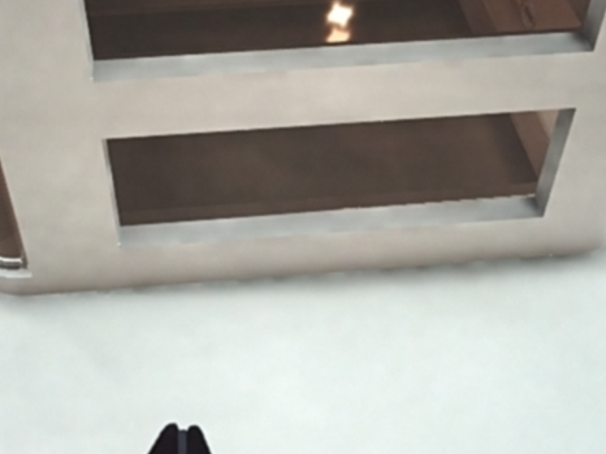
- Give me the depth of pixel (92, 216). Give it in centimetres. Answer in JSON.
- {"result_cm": 20.9}
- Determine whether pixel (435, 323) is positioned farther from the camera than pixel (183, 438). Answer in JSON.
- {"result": true}
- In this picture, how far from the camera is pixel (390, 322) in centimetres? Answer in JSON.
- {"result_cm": 22.5}
